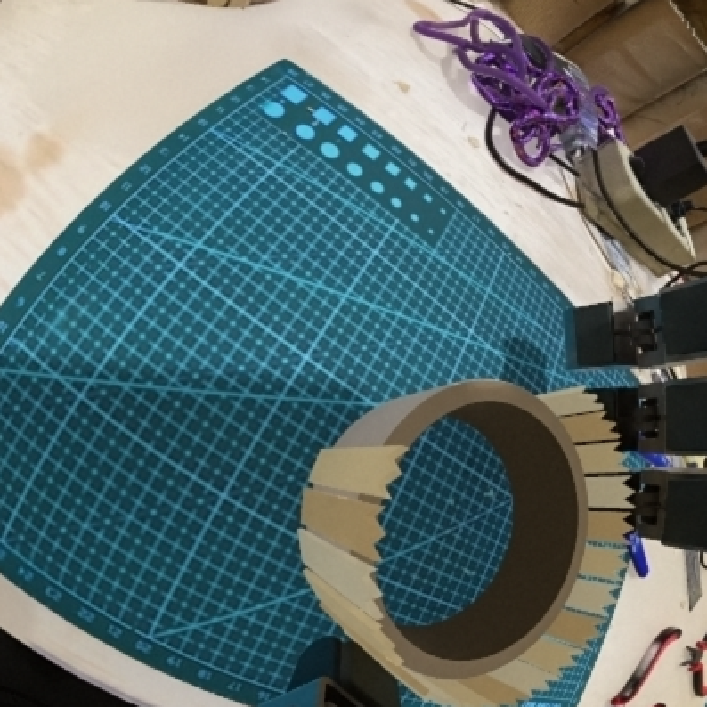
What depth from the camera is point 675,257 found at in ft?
0.79

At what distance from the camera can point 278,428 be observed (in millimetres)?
126

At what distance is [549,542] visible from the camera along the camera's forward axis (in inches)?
5.10

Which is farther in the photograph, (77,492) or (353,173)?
(353,173)

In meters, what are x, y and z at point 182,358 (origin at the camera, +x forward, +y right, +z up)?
(0.118, -0.051, -0.001)

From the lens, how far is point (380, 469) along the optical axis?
8.5 centimetres

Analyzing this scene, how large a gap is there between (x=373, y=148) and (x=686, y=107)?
342 millimetres

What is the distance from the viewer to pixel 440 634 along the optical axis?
116 millimetres

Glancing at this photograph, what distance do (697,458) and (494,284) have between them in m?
0.21

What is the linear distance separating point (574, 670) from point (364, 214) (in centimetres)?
24.1

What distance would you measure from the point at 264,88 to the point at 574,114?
0.595 ft

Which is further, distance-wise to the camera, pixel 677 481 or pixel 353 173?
pixel 353 173

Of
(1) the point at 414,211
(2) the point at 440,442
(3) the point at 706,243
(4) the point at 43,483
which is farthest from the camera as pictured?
(3) the point at 706,243

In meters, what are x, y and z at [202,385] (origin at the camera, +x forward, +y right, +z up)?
(0.119, -0.045, -0.009)

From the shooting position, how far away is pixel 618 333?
0.14 meters

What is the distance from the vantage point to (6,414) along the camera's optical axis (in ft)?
0.30

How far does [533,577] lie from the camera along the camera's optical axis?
0.13 metres

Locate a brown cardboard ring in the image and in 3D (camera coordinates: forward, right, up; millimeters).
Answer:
(444, 656), at (94, 23, -85)
